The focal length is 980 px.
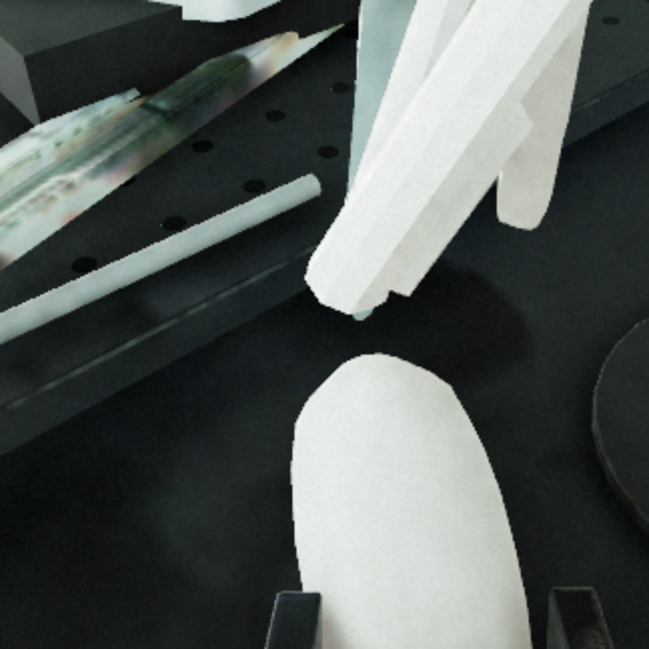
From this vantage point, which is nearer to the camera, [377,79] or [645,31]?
[377,79]

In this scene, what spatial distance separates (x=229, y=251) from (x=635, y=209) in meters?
0.122

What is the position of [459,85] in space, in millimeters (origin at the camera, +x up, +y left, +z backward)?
(23, -13, -90)

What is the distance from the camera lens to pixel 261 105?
290 mm

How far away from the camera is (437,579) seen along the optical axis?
0.153 metres

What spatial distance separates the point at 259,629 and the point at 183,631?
0.048ft

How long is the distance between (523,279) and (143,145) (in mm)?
107

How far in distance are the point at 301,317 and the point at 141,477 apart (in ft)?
0.196

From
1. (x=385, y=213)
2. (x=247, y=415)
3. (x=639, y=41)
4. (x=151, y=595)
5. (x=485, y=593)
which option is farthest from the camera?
(x=639, y=41)

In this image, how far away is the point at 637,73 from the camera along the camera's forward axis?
299mm

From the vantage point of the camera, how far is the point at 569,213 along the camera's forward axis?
0.919ft

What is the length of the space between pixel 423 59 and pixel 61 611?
130mm

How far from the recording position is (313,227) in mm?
247

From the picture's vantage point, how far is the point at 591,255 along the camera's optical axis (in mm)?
267

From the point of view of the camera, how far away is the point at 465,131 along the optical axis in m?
0.093

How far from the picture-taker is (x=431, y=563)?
0.154m

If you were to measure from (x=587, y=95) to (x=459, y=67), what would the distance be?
216mm

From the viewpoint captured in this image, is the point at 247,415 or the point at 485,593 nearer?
the point at 485,593

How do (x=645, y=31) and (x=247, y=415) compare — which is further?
(x=645, y=31)

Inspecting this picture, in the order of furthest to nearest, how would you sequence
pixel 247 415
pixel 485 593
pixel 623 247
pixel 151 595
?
pixel 623 247, pixel 247 415, pixel 151 595, pixel 485 593

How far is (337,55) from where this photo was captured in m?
0.311

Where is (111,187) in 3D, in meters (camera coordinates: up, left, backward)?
(0.035, 0.054, -0.253)

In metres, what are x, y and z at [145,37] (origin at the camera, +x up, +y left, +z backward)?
(0.078, 0.048, -0.264)
